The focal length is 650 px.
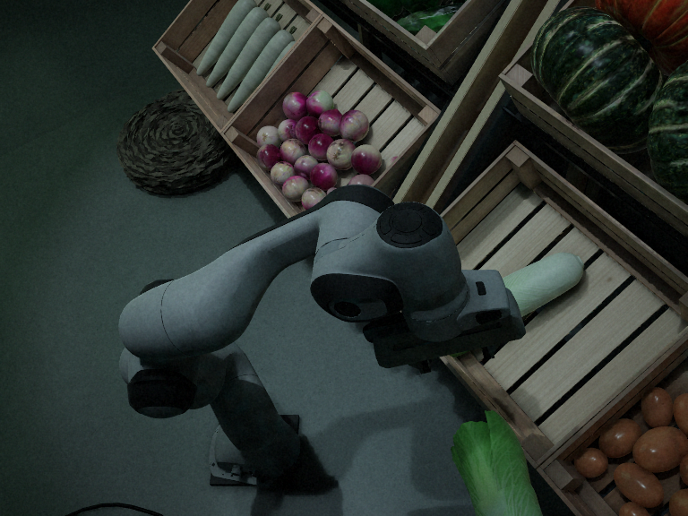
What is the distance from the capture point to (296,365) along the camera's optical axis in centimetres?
172.6

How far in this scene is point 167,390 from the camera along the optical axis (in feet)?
3.111

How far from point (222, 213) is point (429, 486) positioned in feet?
3.472

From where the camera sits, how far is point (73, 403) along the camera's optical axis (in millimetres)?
1748

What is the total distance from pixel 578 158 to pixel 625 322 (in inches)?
11.81

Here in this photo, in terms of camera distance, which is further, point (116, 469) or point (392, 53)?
point (392, 53)

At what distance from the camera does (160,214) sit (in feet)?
6.921

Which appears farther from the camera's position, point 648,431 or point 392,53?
point 392,53

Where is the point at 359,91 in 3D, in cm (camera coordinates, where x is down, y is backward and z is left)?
(-39.0, -153.0, -3.7)

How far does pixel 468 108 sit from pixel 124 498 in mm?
1206

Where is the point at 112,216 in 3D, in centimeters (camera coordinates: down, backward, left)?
(-13.6, -213.3, 75.8)

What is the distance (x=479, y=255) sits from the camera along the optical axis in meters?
1.291

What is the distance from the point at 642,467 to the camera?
99.8cm

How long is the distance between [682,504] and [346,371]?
2.915 feet

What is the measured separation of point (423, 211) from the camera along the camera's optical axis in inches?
28.23

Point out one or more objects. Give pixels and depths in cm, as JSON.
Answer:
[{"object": "wooden crate", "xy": [561, 316], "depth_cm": 118.1}, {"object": "brown oval food", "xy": [597, 461], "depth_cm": 104.3}, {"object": "round vegetable", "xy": [324, 103], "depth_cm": 150.5}, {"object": "green cabbage", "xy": [550, 270], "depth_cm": 114.5}]

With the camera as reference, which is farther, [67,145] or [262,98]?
[67,145]

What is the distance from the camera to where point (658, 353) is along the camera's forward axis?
3.202 ft
